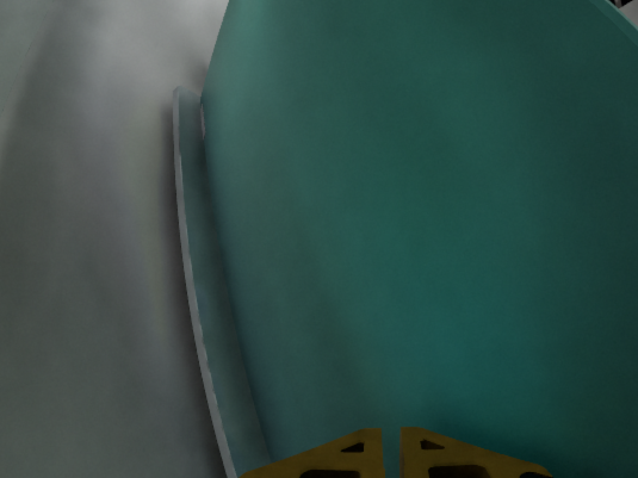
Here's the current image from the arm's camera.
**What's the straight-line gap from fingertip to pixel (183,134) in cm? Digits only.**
28.1

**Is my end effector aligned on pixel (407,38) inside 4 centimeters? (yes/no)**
No.

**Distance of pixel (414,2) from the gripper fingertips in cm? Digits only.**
10.8

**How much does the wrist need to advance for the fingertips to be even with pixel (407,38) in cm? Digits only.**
4.0

